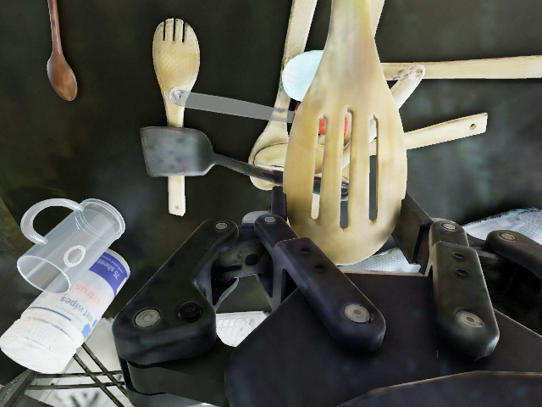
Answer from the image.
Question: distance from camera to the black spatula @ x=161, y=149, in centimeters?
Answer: ~46.7cm

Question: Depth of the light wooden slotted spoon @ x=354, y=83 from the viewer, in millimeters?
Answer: ~146mm

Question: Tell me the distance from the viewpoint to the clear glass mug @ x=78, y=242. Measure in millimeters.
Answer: ~500mm

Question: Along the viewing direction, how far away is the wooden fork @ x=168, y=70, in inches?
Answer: ~16.2in

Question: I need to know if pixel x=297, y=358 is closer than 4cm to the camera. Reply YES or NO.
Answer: NO

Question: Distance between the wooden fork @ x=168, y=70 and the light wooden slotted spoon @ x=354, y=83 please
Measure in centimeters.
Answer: ~34.0cm

